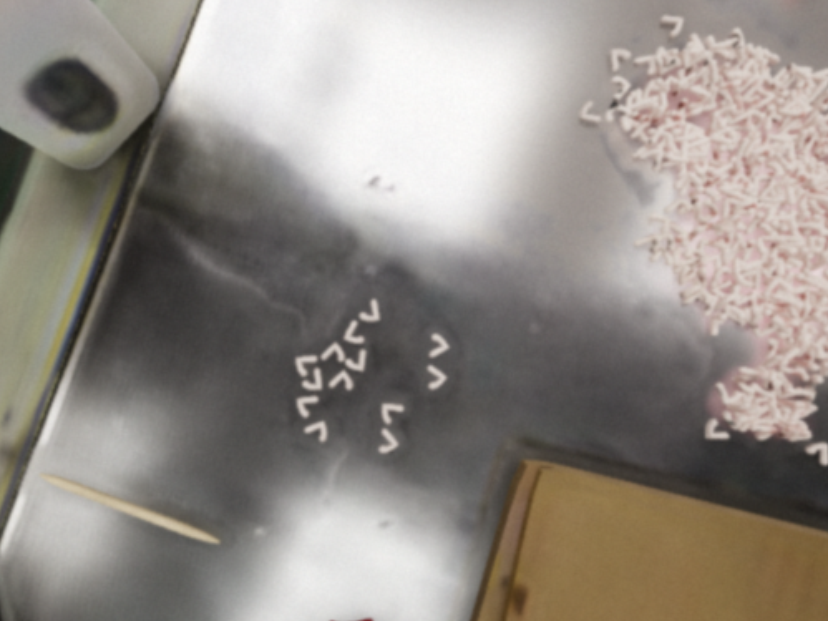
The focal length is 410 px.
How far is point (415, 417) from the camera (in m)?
0.144
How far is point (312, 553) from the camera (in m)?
0.144
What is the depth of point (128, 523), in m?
0.144
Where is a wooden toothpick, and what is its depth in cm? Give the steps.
Pixel: (183, 527)
Endpoints: (39, 474), (218, 541)
Apparent size = √((218 − 39)² + (541 − 474)²) = 191 px
Real size ≈ 6.6 cm
Distance = focal length × real size ÷ apparent size = 410 × 6.6 ÷ 191 = 14.2 cm
